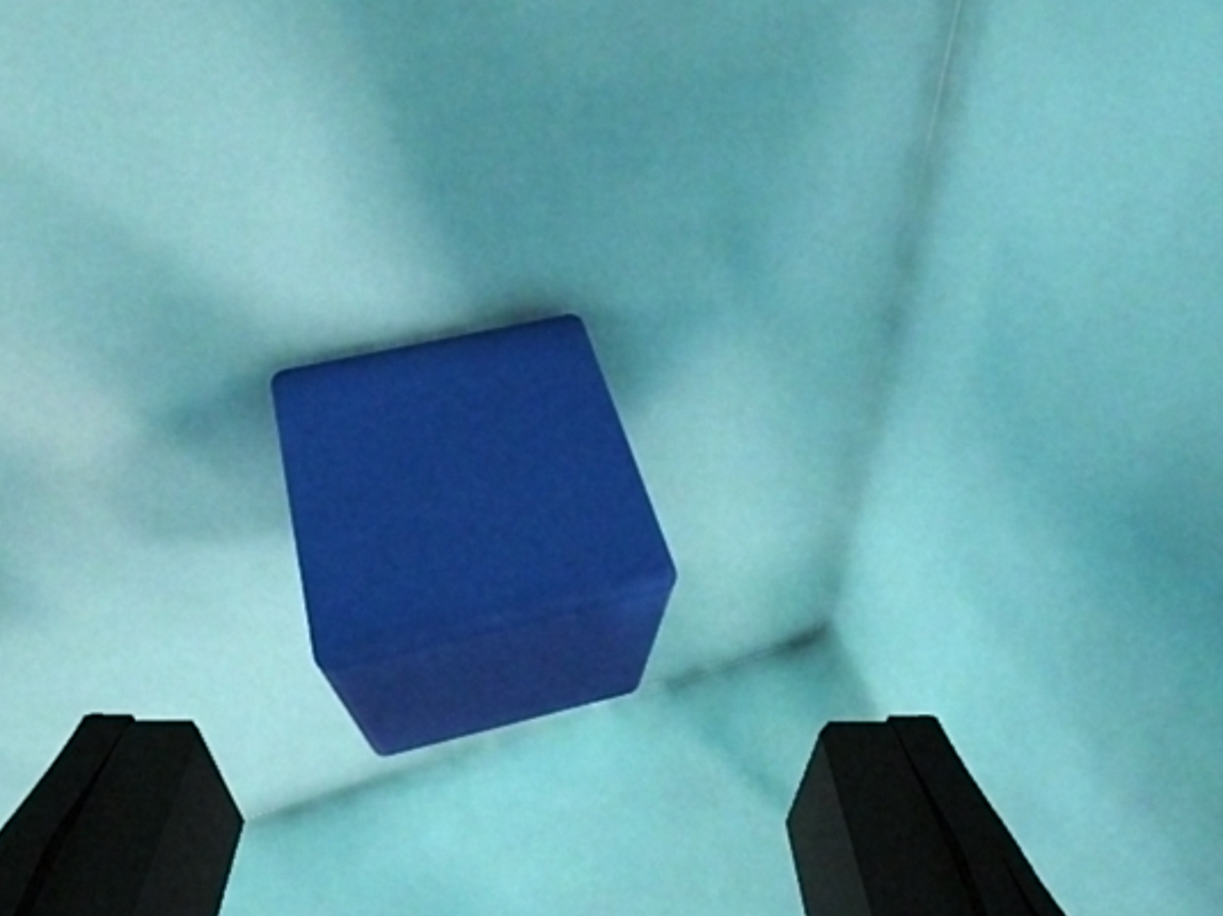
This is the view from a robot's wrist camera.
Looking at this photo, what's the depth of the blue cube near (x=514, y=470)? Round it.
8 cm

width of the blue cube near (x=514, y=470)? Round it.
3 cm

